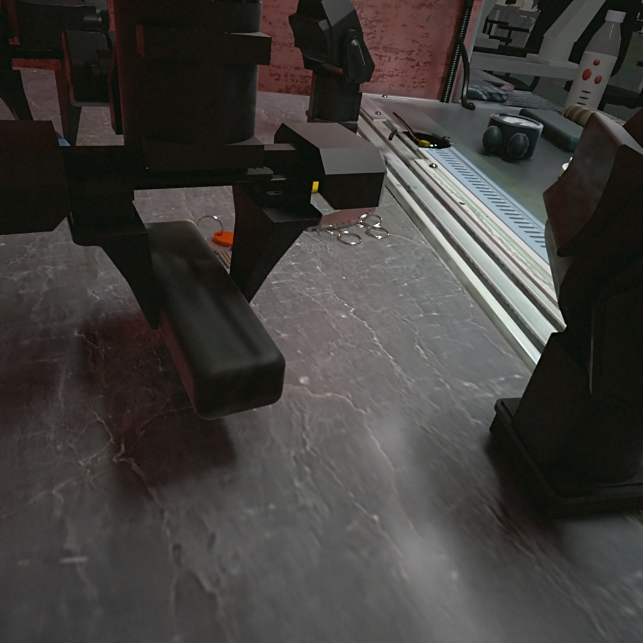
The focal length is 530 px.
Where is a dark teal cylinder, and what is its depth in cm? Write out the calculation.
Position in the image: (525, 135)
Edges: (486, 128), (536, 144)
Size in the image = sqrt((536 - 486)^2 + (144 - 128)^2) = 52 px
Real size ≈ 7.7 cm
Depth = focal length * real size / size in the image = 530 * 7.7 / 52 = 78.5 cm
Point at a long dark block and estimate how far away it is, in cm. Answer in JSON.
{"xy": [199, 338], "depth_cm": 23.5}
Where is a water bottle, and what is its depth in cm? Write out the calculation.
Position in the image: (597, 73)
Edges: (581, 59), (611, 71)
Size in the image = sqrt((611 - 581)^2 + (71 - 59)^2) = 32 px
Real size ≈ 6.0 cm
Depth = focal length * real size / size in the image = 530 * 6.0 / 32 = 99.4 cm
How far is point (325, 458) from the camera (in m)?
0.266
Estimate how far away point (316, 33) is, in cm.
64.4
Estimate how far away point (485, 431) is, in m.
0.295
